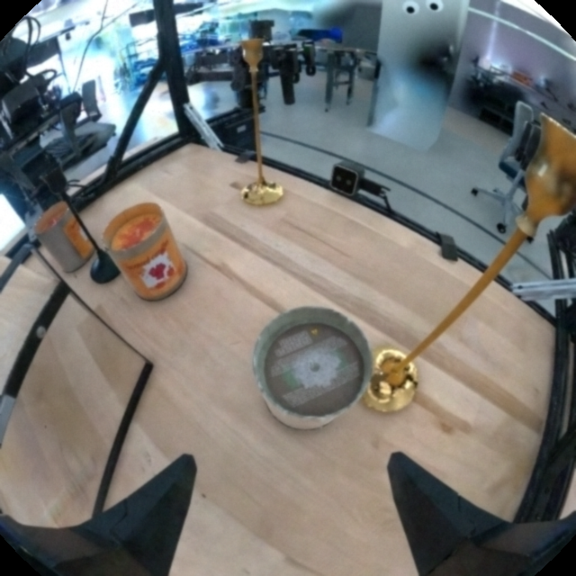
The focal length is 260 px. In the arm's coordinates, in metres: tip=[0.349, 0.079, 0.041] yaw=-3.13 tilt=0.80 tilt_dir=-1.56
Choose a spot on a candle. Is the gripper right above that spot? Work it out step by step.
Candle: pixel (263, 346)
Where the gripper would land: (290, 458)
Gap right in the picture ~ -0.019 m
Gap up in the picture ~ 0.079 m
Picture right, in the arm's axes = (cos(yaw), sin(yaw)) = (cos(-3.13), sin(-3.13)) = (-1.000, -0.012)
Picture up, in the arm's axes = (-sin(yaw), cos(yaw)) = (0.012, -1.000)
Move = gap right * picture right + gap up * picture up = -0.019 * (-1.000, -0.012) + 0.079 * (0.012, -1.000) = (0.020, -0.079) m
Goal = tip + move = (0.349, 0.079) + (0.020, -0.079) = (0.369, 0.000) m
Length of the move = sqrt(0.020**2 + (-0.079)**2) = 0.081 m
Lined up (within 0.02 m)? 0.081 >= 0.02, so no
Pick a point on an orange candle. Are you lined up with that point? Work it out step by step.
Orange candle: pixel (165, 268)
Where the gripper would land: (290, 458)
Gap right in the picture ~ -0.135 m
Gap up in the picture ~ 0.177 m
Picture right, in the arm's axes = (cos(yaw), sin(yaw)) = (cos(-3.13), sin(-3.13)) = (-1.000, -0.012)
Picture up, in the arm's axes = (-sin(yaw), cos(yaw)) = (0.012, -1.000)
Move = gap right * picture right + gap up * picture up = -0.135 * (-1.000, -0.012) + 0.177 * (0.012, -1.000) = (0.137, -0.175) m
Goal = tip + move = (0.349, 0.079) + (0.137, -0.175) = (0.486, -0.096) m
Length of the move = sqrt(0.137**2 + (-0.175)**2) = 0.222 m
Lined up (within 0.02 m)? 0.222 >= 0.02, so no
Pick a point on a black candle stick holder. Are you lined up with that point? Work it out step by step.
Black candle stick holder: pixel (58, 184)
Where the gripper would land: (290, 458)
Gap right in the picture ~ -0.254 m
Gap up in the picture ~ 0.212 m
Picture right, in the arm's axes = (cos(yaw), sin(yaw)) = (cos(-3.13), sin(-3.13)) = (-1.000, -0.012)
Picture up, in the arm's axes = (-sin(yaw), cos(yaw)) = (0.012, -1.000)
Move = gap right * picture right + gap up * picture up = -0.254 * (-1.000, -0.012) + 0.212 * (0.012, -1.000) = (0.257, -0.209) m
Goal = tip + move = (0.349, 0.079) + (0.257, -0.209) = (0.606, -0.130) m
Length of the move = sqrt(0.257**2 + (-0.209)**2) = 0.331 m
Lined up (within 0.02 m)? 0.331 >= 0.02, so no
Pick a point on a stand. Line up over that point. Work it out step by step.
Stand: pixel (36, 306)
Where the gripper would land: (290, 458)
Gap right in the picture ~ -0.156 m
Gap up in the picture ~ 0.062 m
Picture right, in the arm's axes = (cos(yaw), sin(yaw)) = (cos(-3.13), sin(-3.13)) = (-1.000, -0.012)
Picture up, in the arm's axes = (-sin(yaw), cos(yaw)) = (0.012, -1.000)
Move = gap right * picture right + gap up * picture up = -0.156 * (-1.000, -0.012) + 0.062 * (0.012, -1.000) = (0.157, -0.060) m
Goal = tip + move = (0.349, 0.079) + (0.157, -0.060) = (0.506, 0.019) m
Length of the move = sqrt(0.157**2 + (-0.060)**2) = 0.168 m
Lined up before the move (within 0.02 m)? 0.168 >= 0.02, so no
